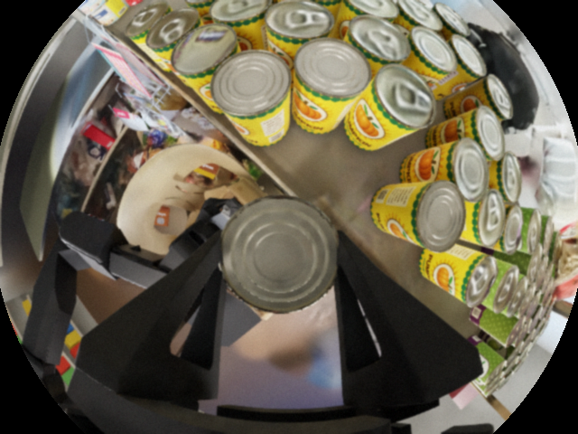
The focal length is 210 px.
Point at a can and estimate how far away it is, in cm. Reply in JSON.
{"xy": [296, 242], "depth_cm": 8.8}
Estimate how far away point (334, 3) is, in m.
0.107
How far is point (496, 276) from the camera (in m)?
0.128
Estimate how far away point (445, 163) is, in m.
0.126
